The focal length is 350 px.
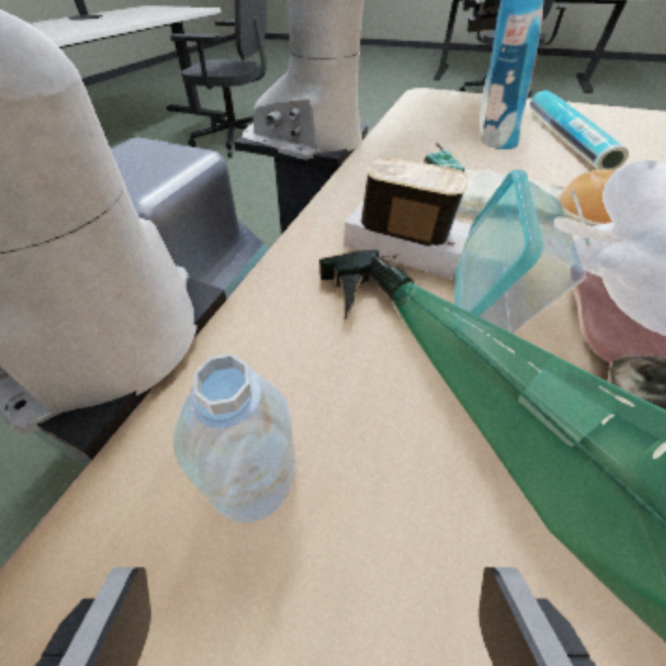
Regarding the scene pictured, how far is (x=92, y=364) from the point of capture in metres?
0.244

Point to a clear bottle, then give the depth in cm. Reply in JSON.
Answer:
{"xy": [232, 437], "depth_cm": 16.2}

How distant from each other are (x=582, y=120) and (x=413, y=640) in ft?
2.452

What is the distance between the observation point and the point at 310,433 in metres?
0.277

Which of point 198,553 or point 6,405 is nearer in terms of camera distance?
point 198,553

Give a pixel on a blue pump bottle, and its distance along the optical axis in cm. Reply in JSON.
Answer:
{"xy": [512, 86], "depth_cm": 52.4}

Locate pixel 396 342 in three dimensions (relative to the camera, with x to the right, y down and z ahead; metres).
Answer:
(0.055, -0.001, 0.330)

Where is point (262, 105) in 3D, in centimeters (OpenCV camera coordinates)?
(-12.6, -40.3, 53.1)

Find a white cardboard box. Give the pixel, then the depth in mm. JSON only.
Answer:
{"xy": [441, 256], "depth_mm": 366}

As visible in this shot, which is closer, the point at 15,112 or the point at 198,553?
the point at 15,112

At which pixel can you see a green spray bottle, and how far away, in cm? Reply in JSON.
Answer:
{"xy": [644, 543], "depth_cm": 18.6}

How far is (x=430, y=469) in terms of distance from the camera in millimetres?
267

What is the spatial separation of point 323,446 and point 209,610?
0.107 meters

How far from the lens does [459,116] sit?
69.7 cm

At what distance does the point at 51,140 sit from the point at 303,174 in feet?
1.616

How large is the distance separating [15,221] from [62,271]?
1.47 inches

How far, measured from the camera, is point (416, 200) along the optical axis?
0.331 m

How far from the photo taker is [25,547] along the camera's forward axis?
228 millimetres

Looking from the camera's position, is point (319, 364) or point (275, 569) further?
point (319, 364)

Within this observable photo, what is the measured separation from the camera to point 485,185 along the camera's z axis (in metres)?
0.463

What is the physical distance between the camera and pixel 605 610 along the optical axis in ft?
0.753
